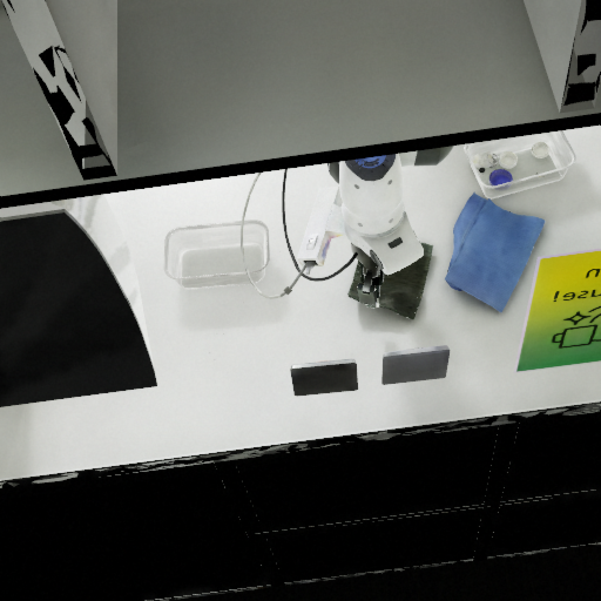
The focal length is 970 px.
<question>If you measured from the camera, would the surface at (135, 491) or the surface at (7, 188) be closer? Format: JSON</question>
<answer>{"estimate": "surface at (7, 188)"}</answer>
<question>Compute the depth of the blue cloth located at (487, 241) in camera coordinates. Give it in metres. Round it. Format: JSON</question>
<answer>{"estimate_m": 1.6}</answer>
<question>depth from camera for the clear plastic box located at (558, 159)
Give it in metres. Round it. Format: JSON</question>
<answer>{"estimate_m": 1.7}</answer>
